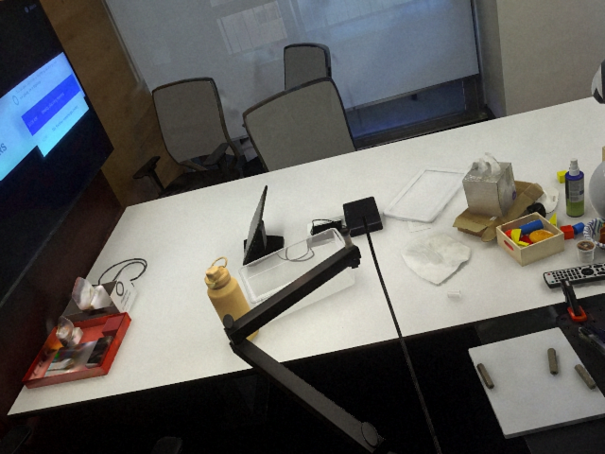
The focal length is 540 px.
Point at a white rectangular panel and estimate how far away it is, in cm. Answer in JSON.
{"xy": [526, 360], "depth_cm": 108.4}
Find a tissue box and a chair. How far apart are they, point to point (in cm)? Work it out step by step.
Tissue box: at (478, 184), depth ≈ 163.1 cm
Chair: at (215, 161), depth ≈ 295.6 cm
Gap across the image ≈ 103.0 cm
Depth gap = 295.6 - 163.1 = 132.5 cm
Distance = √(gap across the image² + depth gap²) = √(103.0² + 132.5²) = 167.8 cm
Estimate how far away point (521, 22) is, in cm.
309.1
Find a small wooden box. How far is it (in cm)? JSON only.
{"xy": [524, 253], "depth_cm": 150.9}
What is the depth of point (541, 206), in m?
1.65
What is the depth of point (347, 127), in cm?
260.9
